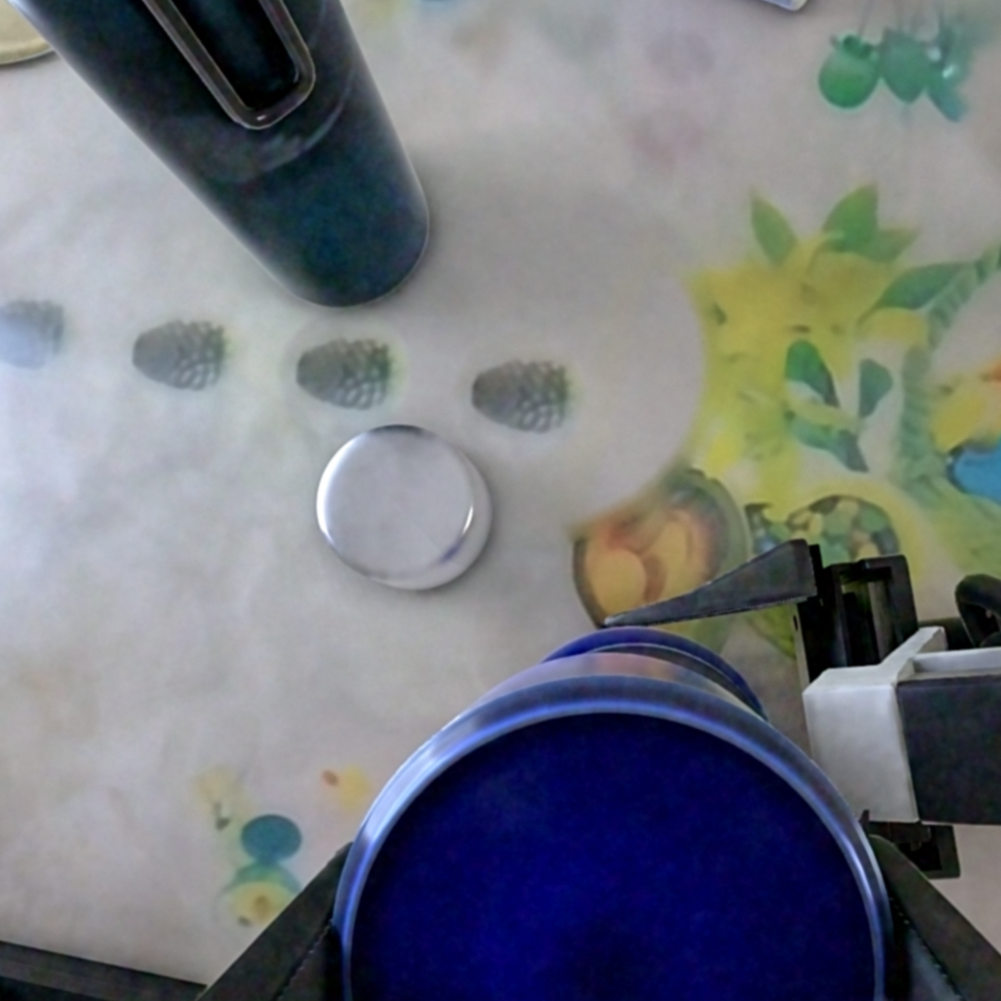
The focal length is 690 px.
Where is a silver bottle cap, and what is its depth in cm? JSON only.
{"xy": [425, 526], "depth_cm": 28.7}
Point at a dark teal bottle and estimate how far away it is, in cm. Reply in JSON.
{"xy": [300, 127], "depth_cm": 23.0}
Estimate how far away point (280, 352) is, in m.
0.336
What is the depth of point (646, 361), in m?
0.328
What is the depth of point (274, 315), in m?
0.338
